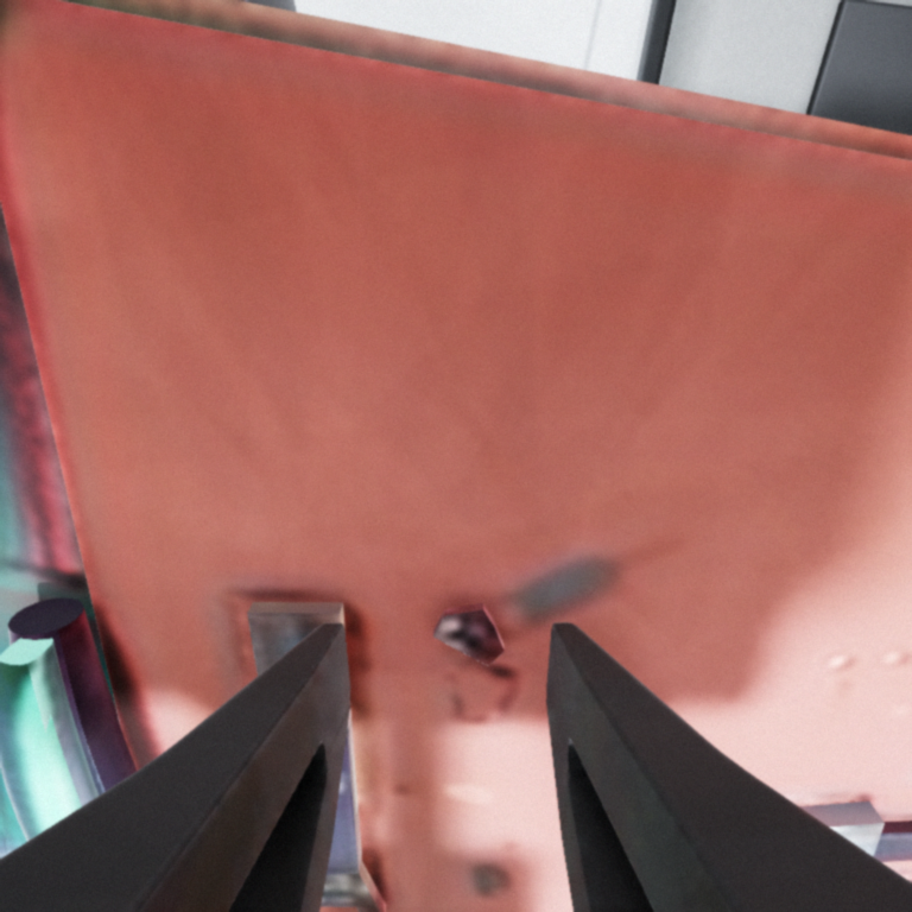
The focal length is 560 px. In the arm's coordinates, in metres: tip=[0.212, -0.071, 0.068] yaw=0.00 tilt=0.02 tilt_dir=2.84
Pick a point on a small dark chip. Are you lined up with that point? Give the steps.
Small dark chip: pixel (460, 624)
Spot straight below the gripper: (450, 604)
Error right in the image ≈ 0.002 m
Error up in the image ≈ -0.002 m
Image right, in the arm's axes = (cos(yaw), sin(yaw)) = (cos(0.00), sin(0.00)) = (1.000, 0.000)
Image up, in the arm's axes = (-sin(yaw), cos(yaw)) = (0.000, 1.000)
Move = error right · image right + error up · image up = 0.002 · (1.000, 0.000) + (-0.002) · (0.000, 1.000) = (0.002, -0.002) m
Target = tip + move = (0.212, -0.071) + (0.002, -0.002) = (0.214, -0.073) m
Distance to move = √(0.002² + (-0.002)²) = 0.003 m
Lined up (within 0.02 m)? 0.003 < 0.02, so yes
